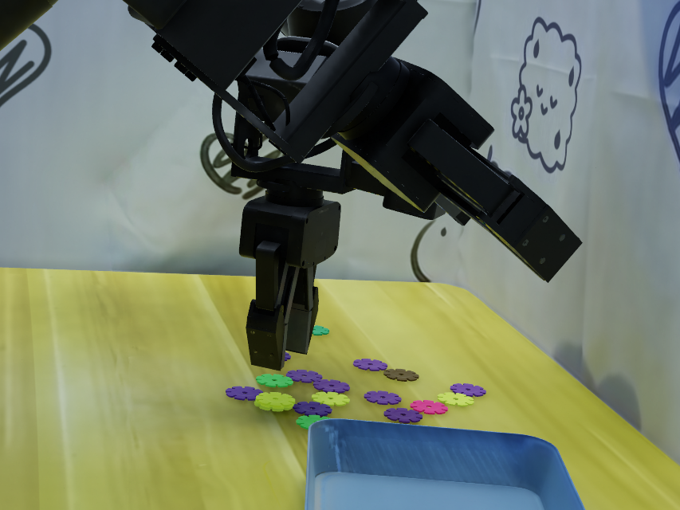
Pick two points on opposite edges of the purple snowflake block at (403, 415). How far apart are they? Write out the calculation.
Real span ≈ 3.3 cm
Edge pixels: (384, 415), (422, 415)
Span in pixels = 422 - 384 = 38 px
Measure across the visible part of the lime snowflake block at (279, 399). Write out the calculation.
Real span ≈ 3.2 cm
Edge pixels: (256, 399), (294, 399)
Span in pixels = 294 - 256 = 38 px
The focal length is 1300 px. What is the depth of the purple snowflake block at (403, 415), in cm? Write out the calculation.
Distance = focal length * real span / span in pixels = 1300 * 3.3 / 38 = 112.9 cm
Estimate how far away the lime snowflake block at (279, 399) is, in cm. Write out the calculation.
Distance = focal length * real span / span in pixels = 1300 * 3.2 / 38 = 109.5 cm
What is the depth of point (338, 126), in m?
0.63
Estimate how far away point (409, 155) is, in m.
0.63
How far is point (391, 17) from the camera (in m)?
0.62
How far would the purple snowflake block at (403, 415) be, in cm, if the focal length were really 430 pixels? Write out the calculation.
Distance = focal length * real span / span in pixels = 430 * 3.3 / 38 = 37.3 cm
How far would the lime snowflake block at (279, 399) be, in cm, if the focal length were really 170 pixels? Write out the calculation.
Distance = focal length * real span / span in pixels = 170 * 3.2 / 38 = 14.3 cm
